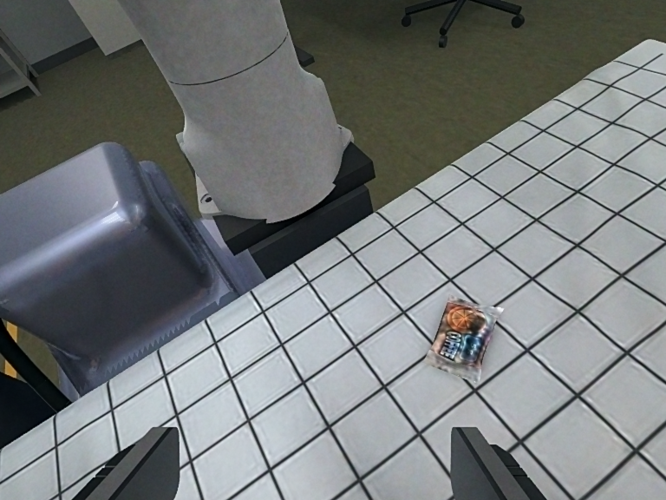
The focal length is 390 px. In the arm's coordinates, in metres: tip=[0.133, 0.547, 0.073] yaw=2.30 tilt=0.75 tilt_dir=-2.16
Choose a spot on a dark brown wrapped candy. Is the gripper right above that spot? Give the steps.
Dark brown wrapped candy: pixel (453, 349)
Where the gripper would land: (376, 498)
Error right in the image ≈ 0.062 m
Error up in the image ≈ 0.088 m
Image right, in the arm's axes = (cos(yaw), sin(yaw)) = (cos(2.30), sin(2.30)) = (-0.666, 0.746)
Image up, in the arm's axes = (-sin(yaw), cos(yaw)) = (-0.746, -0.666)
Move = error right × image right + error up × image up = 0.062 × (-0.666, 0.746) + 0.088 × (-0.746, -0.666) = (-0.107, -0.012) m
Goal = tip + move = (0.133, 0.547) + (-0.107, -0.012) = (0.026, 0.535) m
Distance to move = √((-0.107)² + (-0.012)²) = 0.108 m
Lined up (within 0.02 m)? 0.108 ≥ 0.02, so no
